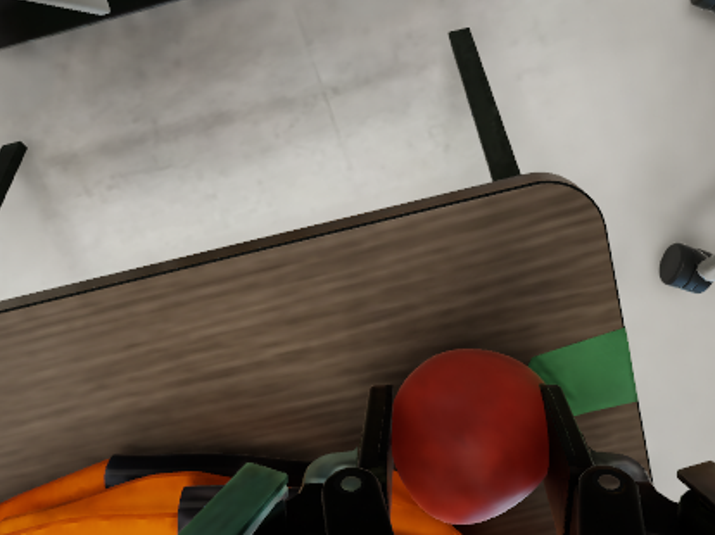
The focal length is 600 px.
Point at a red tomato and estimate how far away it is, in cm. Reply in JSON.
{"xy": [468, 440], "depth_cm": 14.3}
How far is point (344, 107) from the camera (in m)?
0.846
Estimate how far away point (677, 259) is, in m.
0.837
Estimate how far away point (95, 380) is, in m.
0.180
